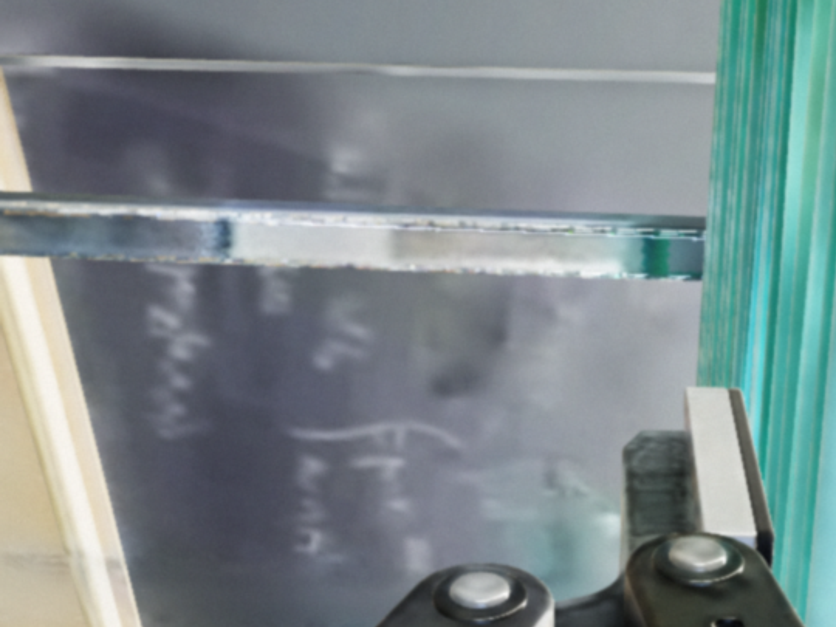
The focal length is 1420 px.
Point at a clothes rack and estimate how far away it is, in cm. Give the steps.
Position in the image: (573, 256)
Endpoints: (351, 269), (353, 204)
Size in the image = sqrt((353 - 351)**2 + (269 - 204)**2) = 65 px
True size ~ 3.0 cm
Depth = focal length * true size / size in the image = 1420 * 3.0 / 65 = 65.5 cm
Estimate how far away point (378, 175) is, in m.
1.63
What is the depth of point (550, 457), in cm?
188.4
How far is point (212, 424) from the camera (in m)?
1.86
